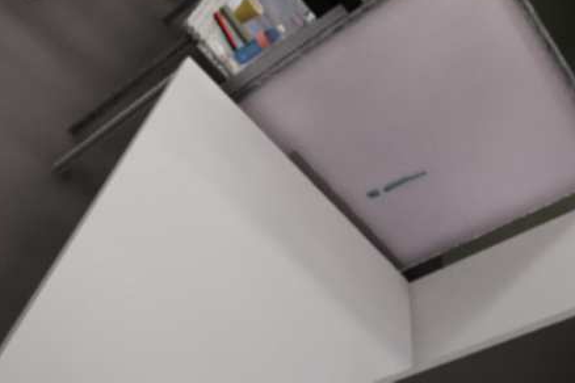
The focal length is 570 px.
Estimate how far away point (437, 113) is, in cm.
204.2
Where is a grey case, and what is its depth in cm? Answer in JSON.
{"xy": [234, 19], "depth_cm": 220.0}
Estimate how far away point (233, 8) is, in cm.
230.3
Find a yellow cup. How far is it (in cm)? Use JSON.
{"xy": [246, 12], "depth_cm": 222.6}
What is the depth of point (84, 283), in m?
1.15
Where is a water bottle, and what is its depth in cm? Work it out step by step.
Position in the image: (251, 47)
Edges: (236, 60), (283, 27)
Apparent size = √((283 - 236)² + (60 - 27)²) = 57 px
Physical size ≈ 21.6 cm
Distance from the camera = focal length × physical size / apparent size = 570 × 21.6 / 57 = 216.0 cm
